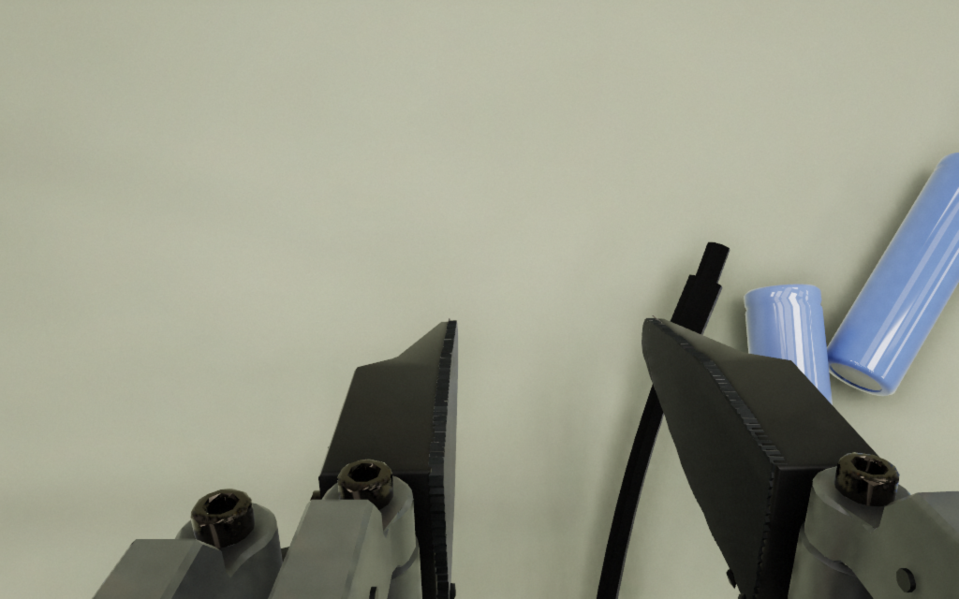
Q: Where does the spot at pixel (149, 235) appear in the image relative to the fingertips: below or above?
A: Above.
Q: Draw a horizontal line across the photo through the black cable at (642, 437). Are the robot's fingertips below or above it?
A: Above.
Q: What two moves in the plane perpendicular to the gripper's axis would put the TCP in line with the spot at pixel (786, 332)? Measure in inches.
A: Right 2.4 inches and down 0.5 inches.
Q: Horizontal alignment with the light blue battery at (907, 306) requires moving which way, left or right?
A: Right.
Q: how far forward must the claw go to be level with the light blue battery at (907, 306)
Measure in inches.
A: 1.2 inches.
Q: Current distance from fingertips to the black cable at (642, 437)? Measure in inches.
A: 1.9 inches.
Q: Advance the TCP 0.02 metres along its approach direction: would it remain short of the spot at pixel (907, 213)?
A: Yes.
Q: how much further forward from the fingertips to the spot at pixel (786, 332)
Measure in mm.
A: 29 millimetres.
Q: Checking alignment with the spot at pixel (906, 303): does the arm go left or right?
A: Right.
